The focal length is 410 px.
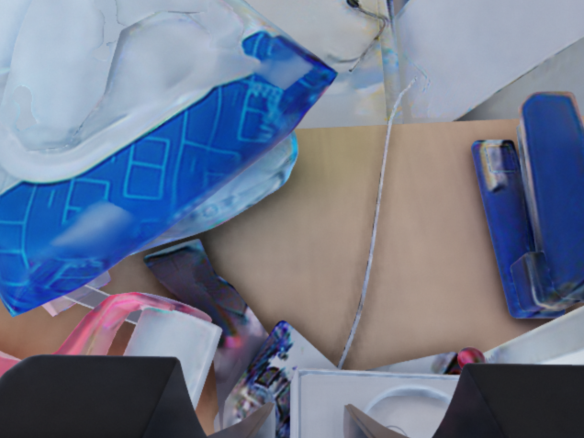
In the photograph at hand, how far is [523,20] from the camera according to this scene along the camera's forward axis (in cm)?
34.1

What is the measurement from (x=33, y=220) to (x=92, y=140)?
0.126ft

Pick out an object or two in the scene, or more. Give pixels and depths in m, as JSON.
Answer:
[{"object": "thin grey-white cord", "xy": [342, 359], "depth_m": 0.216}, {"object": "blue stapler", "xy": [531, 197], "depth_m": 0.236}]

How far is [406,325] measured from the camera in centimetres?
23.6

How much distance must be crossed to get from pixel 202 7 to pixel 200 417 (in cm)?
20.5

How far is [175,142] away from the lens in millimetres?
172

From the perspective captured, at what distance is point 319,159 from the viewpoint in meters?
0.289

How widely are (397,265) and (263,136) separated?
0.119 m

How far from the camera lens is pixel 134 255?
25.7 centimetres

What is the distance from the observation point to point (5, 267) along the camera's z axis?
160 mm

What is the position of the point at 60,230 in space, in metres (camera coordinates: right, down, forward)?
(-0.090, 0.004, 0.159)

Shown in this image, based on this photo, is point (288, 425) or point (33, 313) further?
point (33, 313)

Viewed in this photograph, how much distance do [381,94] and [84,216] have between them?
1.097 feet

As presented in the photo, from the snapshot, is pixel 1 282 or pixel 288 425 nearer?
pixel 1 282

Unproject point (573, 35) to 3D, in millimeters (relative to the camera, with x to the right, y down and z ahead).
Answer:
(213, -140, 301)

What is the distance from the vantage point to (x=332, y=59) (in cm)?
44.2

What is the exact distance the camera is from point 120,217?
0.168 metres
